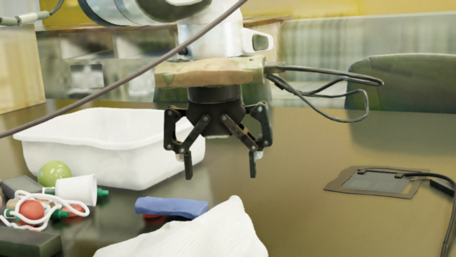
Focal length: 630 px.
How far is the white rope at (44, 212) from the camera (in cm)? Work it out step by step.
Actual size: about 5.9 cm
Endpoints: (42, 229), (47, 194)
Size in the image = sqrt((47 - 42)^2 + (229 - 194)^2) = 35 px
Distance = focal length * actual size / size in the image = 630 * 5.9 / 35 = 106.2 cm
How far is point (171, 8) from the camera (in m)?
0.740
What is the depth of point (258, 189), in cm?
115.9
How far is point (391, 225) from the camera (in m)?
0.951
